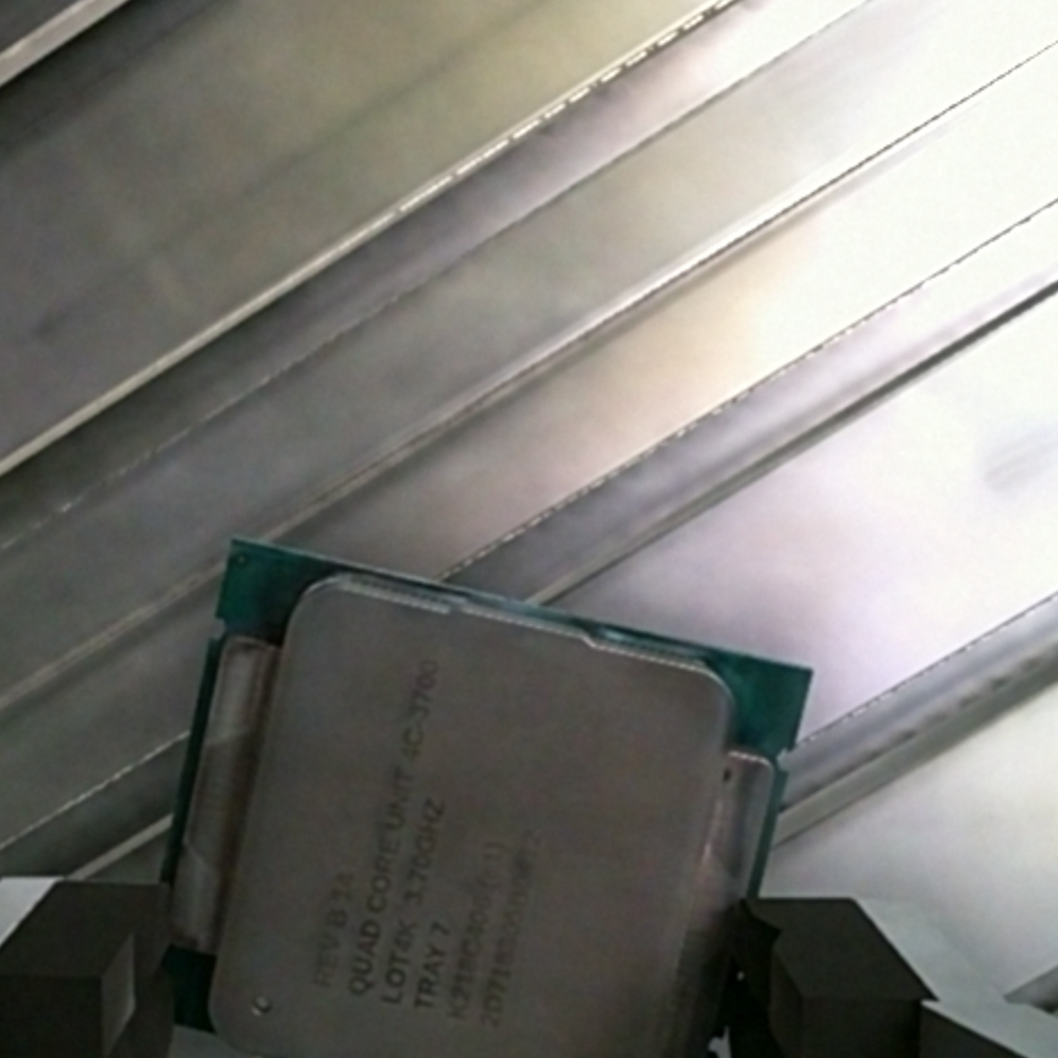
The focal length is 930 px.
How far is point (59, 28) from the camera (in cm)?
11.1
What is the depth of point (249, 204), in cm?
11.0
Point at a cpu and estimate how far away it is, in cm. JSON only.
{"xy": [369, 866], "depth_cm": 8.1}
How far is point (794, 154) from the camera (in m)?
0.107
